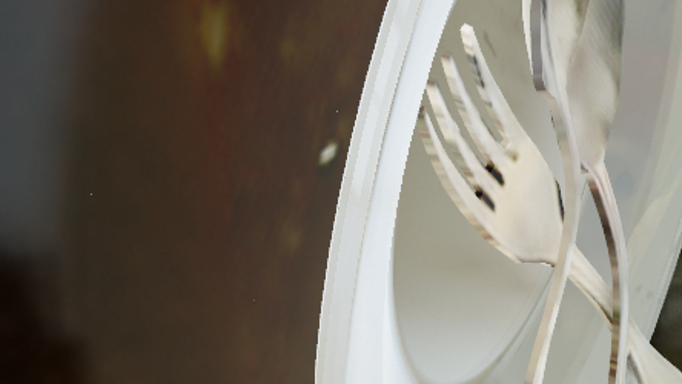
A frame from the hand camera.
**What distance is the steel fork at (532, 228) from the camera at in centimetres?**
18.7 centimeters.

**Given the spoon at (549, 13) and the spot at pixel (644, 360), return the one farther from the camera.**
The spot at pixel (644, 360).

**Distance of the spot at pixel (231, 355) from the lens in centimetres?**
12.6 centimeters.

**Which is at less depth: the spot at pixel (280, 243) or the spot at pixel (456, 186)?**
The spot at pixel (280, 243).

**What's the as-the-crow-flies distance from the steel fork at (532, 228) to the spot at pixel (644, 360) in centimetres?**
8.2 centimeters.

